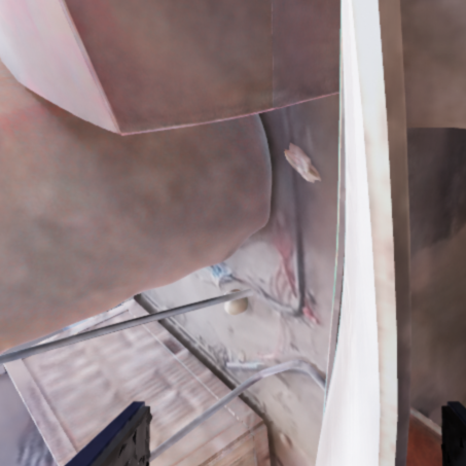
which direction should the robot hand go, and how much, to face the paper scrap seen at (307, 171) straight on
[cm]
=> 1.1 cm right, 12.8 cm up
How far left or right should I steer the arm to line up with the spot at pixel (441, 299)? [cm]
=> 9.9 cm right
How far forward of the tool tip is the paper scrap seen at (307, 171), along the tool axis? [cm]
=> 41.6 cm
